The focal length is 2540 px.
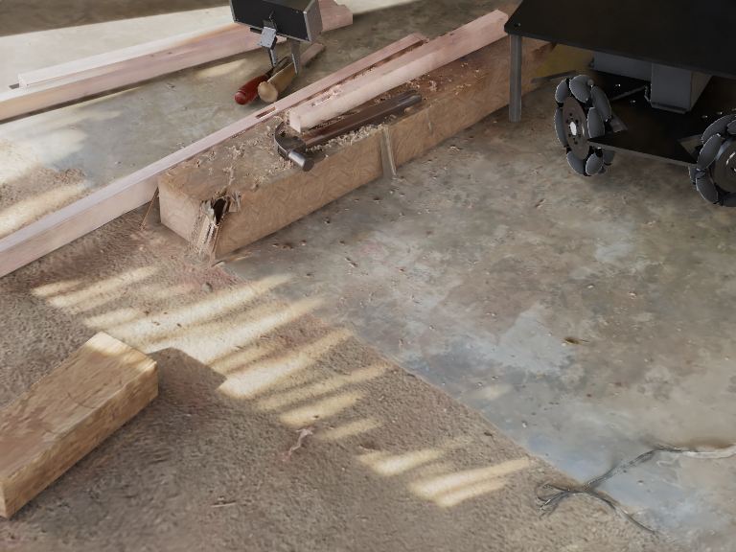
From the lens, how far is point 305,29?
4.45 meters

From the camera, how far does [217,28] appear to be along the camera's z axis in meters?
4.81

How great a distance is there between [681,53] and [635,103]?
237 mm

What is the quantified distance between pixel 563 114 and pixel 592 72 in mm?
93

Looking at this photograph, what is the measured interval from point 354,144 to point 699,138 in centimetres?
58.7

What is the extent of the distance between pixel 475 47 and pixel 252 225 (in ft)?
2.03

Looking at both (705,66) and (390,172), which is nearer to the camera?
(705,66)

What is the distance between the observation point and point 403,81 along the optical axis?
451.8 centimetres

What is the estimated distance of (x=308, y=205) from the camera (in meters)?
4.34

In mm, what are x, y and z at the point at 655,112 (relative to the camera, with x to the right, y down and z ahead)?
(487, -277, 4311)

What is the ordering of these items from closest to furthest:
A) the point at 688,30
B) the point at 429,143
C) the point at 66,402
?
the point at 66,402 → the point at 688,30 → the point at 429,143

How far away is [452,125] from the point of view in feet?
14.86

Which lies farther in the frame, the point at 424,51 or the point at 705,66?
the point at 424,51

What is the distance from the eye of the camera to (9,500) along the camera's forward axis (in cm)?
376.0

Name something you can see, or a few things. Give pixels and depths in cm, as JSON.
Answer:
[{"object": "light wooden beam", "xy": [360, 92], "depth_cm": 445.0}, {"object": "light wooden board", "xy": [131, 71], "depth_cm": 468.8}, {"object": "large wooden block", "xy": [247, 181], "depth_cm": 425.9}, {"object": "chisel", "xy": [265, 89], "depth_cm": 463.0}, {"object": "string", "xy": [547, 505], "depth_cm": 373.9}]

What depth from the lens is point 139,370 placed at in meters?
3.93

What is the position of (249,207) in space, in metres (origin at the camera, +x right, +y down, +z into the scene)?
(-0.197, -0.114, 4.242)

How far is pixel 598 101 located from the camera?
4.29 metres
